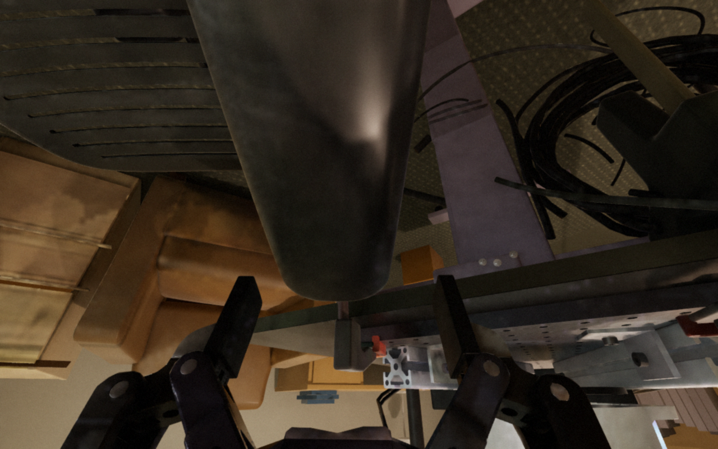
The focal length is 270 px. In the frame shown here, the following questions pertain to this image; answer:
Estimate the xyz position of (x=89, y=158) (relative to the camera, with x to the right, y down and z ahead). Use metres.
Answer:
(-0.426, -0.104, 0.433)

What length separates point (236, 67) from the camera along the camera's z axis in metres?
0.061

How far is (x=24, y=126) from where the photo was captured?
375 mm

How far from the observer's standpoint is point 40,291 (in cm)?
82.7

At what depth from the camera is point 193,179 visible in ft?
3.843

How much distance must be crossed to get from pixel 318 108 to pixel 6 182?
141.4cm

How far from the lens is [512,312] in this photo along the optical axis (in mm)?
209

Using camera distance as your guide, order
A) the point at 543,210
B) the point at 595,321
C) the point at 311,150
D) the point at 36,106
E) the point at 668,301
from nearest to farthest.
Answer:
1. the point at 311,150
2. the point at 668,301
3. the point at 595,321
4. the point at 543,210
5. the point at 36,106

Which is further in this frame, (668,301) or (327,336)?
(327,336)

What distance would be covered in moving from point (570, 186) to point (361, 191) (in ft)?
0.739

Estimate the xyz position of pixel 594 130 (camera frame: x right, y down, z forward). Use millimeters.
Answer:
(843, -336, 978)

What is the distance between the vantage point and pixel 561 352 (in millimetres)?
330

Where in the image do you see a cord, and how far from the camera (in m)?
(672,204), 0.154 m

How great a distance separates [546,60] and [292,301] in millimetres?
1253

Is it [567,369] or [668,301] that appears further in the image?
[567,369]

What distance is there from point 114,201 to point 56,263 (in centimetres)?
27.2

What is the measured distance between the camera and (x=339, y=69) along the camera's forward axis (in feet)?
0.199

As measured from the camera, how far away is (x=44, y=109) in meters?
0.365
